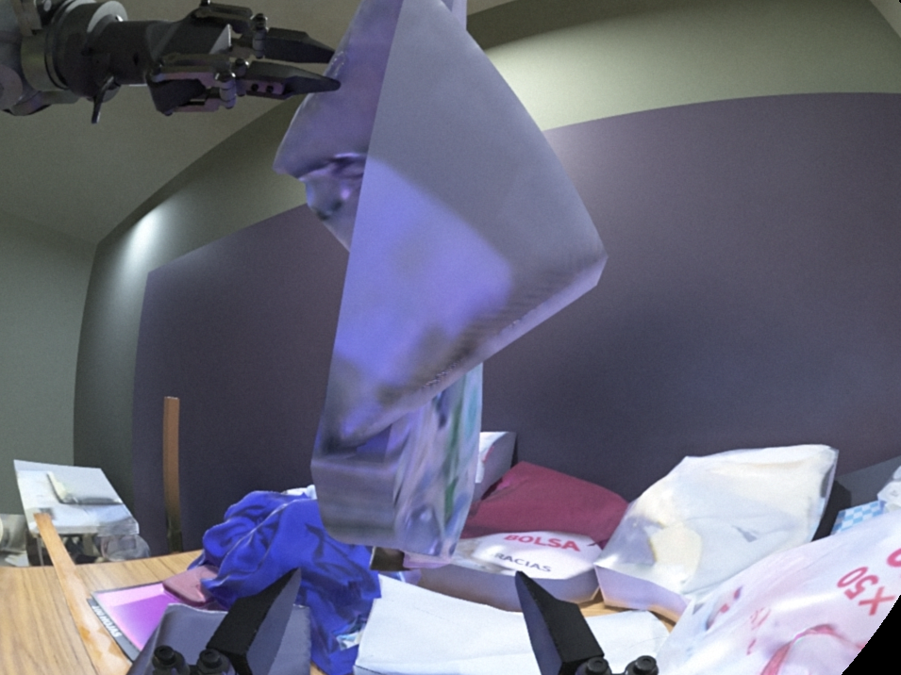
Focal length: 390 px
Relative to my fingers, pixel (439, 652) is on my right.
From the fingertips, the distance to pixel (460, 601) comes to 33.9 cm.
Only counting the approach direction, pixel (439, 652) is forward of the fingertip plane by 15.1 cm.
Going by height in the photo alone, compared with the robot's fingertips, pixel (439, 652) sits lower.
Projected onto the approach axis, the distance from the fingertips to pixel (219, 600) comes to 19.4 cm.
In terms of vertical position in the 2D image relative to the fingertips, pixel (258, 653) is further down.
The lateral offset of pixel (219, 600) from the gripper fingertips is 22.7 cm to the left.
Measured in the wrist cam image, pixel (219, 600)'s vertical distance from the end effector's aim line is 23.1 cm down.
